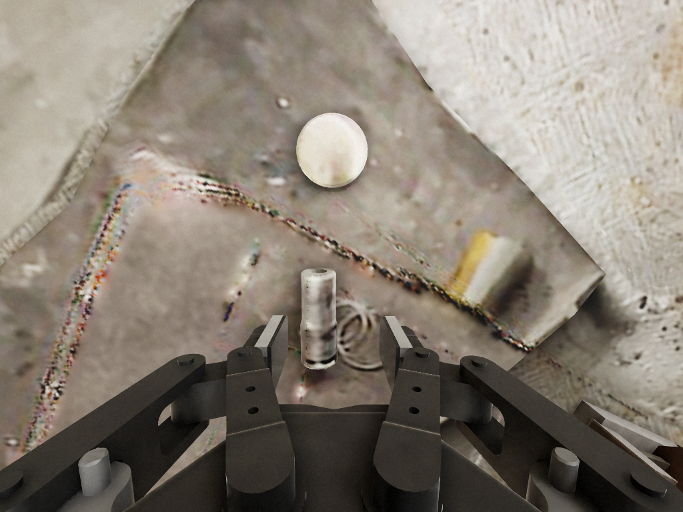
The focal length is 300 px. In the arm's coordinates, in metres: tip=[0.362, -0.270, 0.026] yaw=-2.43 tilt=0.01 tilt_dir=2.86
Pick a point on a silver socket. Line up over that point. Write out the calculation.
Silver socket: pixel (315, 327)
Going straight down, the gripper lands at: (333, 313)
Offset right in the image ≈ -0.011 m
Offset up in the image ≈ -0.006 m
Image right, in the arm's axes = (cos(yaw), sin(yaw)) = (cos(-2.43), sin(-2.43)) = (-0.757, -0.653)
Image up, in the arm's axes = (-sin(yaw), cos(yaw)) = (0.653, -0.757)
Move = offset right * image right + offset up * image up = -0.011 * (-0.757, -0.653) + (-0.006) * (0.653, -0.757) = (0.004, 0.012) m
Target = tip + move = (0.362, -0.270) + (0.004, 0.012) = (0.366, -0.258) m
Length of the move = sqrt(0.004^2 + 0.012^2) = 0.013 m
Lined up to begin with (within 0.02 m)? 0.013 < 0.02, so yes
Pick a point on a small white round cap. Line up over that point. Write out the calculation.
Small white round cap: pixel (332, 153)
Going straight down, the gripper lands at: (333, 313)
Offset right in the image ≈ -0.002 m
Offset up in the image ≈ 0.093 m
Image right, in the arm's axes = (cos(yaw), sin(yaw)) = (cos(-2.43), sin(-2.43)) = (-0.757, -0.653)
Image up, in the arm's axes = (-sin(yaw), cos(yaw)) = (0.653, -0.757)
Move = offset right * image right + offset up * image up = -0.002 * (-0.757, -0.653) + 0.093 * (0.653, -0.757) = (0.062, -0.069) m
Target = tip + move = (0.362, -0.270) + (0.062, -0.069) = (0.424, -0.339) m
Length of the move = sqrt(0.062^2 + (-0.069)^2) = 0.093 m
Lined up to begin with (within 0.02 m)? 0.093 >= 0.02, so no
